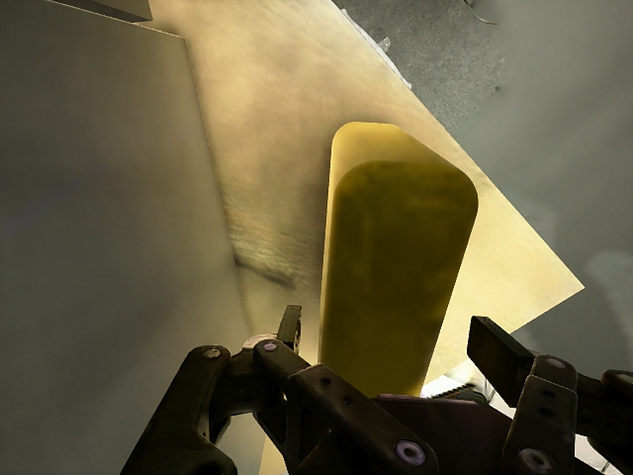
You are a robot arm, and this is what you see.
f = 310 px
Work out how far the surface at 459,447 is from the surface at 285,120. Answer in meters. Leave out the unit.
0.240
Work out how far the surface at 494,92 is from the surface at 193,269. Answer in meters. Leave out the unit.
1.163
Work out how far the surface at 56,422 is from the surface at 456,297. Answer in meters. Leave out the unit.
0.325
Camera-to-surface at 56,422 range? Answer in meters. Leave out the unit.
0.115
Give me the depth of the surface at 456,297. Answer in meters. Leave out the unit.
0.327
